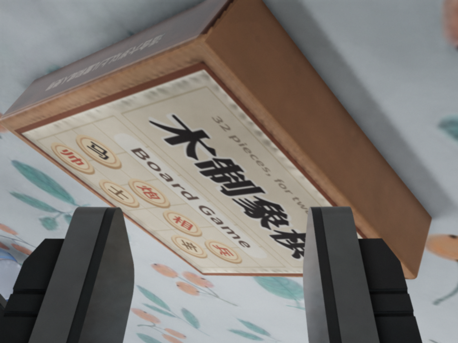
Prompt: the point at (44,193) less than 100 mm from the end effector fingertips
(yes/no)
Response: No

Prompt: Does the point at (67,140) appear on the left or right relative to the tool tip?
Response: Left, judging by the image.

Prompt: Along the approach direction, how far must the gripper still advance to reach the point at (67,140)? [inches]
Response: 3.5 in forward.

